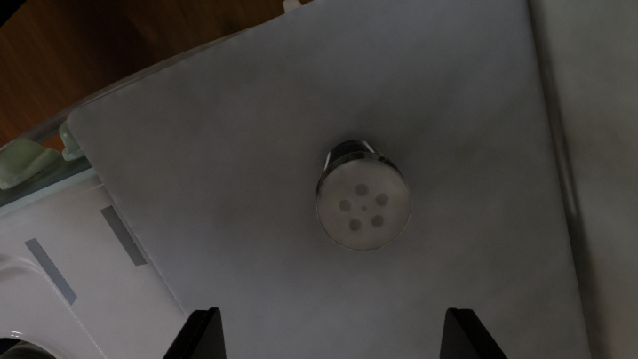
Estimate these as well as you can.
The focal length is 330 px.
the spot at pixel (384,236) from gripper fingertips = 50mm
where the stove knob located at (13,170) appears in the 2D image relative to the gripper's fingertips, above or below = Above
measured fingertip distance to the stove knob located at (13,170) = 320mm
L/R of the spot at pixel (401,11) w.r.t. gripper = Right
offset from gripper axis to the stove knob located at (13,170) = Left 260mm, up 13mm
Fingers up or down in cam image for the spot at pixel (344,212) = Up
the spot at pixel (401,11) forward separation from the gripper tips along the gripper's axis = 133mm
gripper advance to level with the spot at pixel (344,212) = 43mm
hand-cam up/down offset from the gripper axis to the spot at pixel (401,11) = Up 114mm
